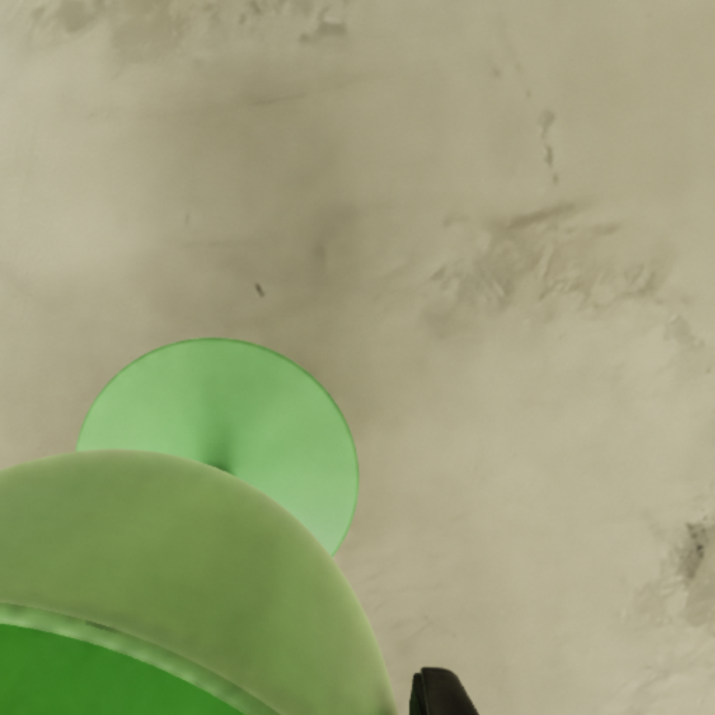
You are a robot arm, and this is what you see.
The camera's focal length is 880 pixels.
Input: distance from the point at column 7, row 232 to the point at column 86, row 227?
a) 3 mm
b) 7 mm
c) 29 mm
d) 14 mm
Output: c)
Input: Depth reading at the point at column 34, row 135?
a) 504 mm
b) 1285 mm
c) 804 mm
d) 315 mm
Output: d)
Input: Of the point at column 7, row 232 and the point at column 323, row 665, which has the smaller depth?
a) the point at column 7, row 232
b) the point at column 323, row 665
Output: b)
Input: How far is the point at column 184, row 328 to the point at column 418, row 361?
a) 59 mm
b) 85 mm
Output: b)
